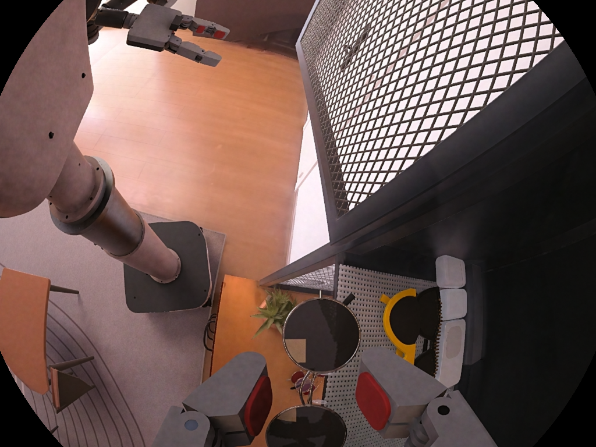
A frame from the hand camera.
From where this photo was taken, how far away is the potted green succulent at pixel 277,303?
549 mm
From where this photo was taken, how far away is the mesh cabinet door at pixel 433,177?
103 mm
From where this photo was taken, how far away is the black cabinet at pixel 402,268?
244 mm
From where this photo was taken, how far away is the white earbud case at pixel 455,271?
252 mm
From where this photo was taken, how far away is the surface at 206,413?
65 mm
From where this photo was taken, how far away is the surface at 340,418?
97 mm
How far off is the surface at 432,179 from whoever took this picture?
104 mm
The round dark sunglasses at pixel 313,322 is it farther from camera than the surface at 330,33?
no
